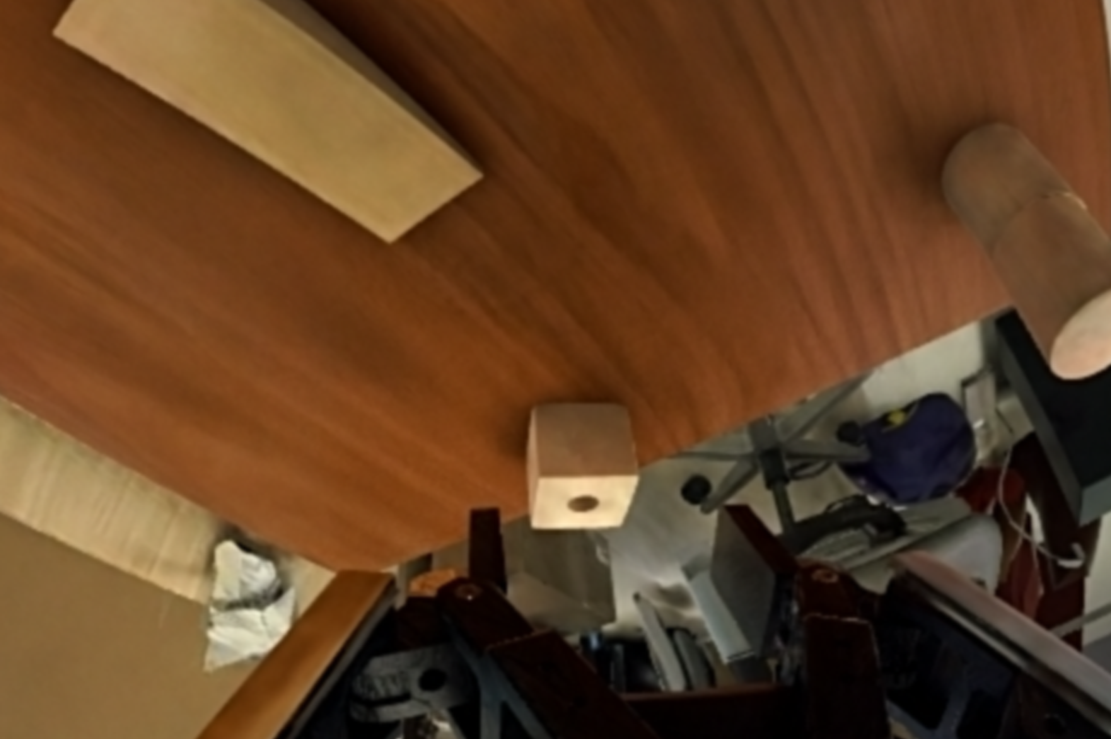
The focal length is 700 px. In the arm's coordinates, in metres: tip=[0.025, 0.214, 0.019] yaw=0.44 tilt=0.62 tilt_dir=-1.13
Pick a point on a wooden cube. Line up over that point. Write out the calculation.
Wooden cube: at (573, 467)
Going straight down, the gripper lands at: (585, 369)
Gap right in the picture ~ -0.004 m
Gap up in the picture ~ -0.015 m
Picture right, in the arm's axes = (cos(yaw), sin(yaw)) = (cos(0.44), sin(0.44)) = (0.905, 0.426)
Picture up, in the arm's axes = (-sin(yaw), cos(yaw)) = (-0.426, 0.905)
Move = gap right * picture right + gap up * picture up = -0.004 * (0.905, 0.426) + (-0.015) * (-0.426, 0.905) = (0.003, -0.015) m
Target = tip + move = (0.025, 0.214) + (0.003, -0.015) = (0.028, 0.199) m
Length of the move = sqrt(0.003**2 + (-0.015)**2) = 0.015 m
Lined up already (within 0.02 m)? 0.015 < 0.02, so yes
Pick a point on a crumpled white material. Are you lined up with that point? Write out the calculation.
Crumpled white material: at (264, 614)
Going straight down, the gripper lands at: (585, 369)
Gap right in the picture ~ -0.129 m
Gap up in the picture ~ -0.136 m
Picture right, in the arm's axes = (cos(yaw), sin(yaw)) = (cos(0.44), sin(0.44)) = (0.905, 0.426)
Picture up, in the arm's axes = (-sin(yaw), cos(yaw)) = (-0.426, 0.905)
Move = gap right * picture right + gap up * picture up = -0.129 * (0.905, 0.426) + (-0.136) * (-0.426, 0.905) = (-0.059, -0.178) m
Target = tip + move = (0.025, 0.214) + (-0.059, -0.178) = (-0.034, 0.036) m
Length of the move = sqrt((-0.059)**2 + (-0.178)**2) = 0.188 m
Lined up (within 0.02 m)? 0.188 >= 0.02, so no
